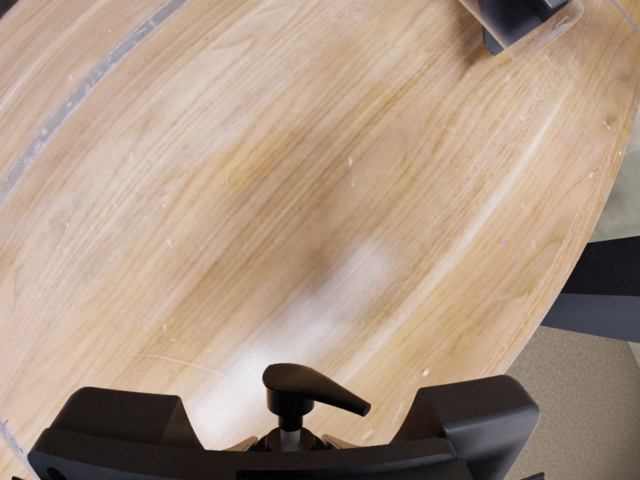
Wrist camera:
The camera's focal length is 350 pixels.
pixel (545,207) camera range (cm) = 28
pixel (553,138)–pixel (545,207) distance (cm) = 8
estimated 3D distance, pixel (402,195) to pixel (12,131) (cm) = 39
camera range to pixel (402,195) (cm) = 27
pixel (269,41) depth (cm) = 28
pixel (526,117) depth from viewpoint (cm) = 29
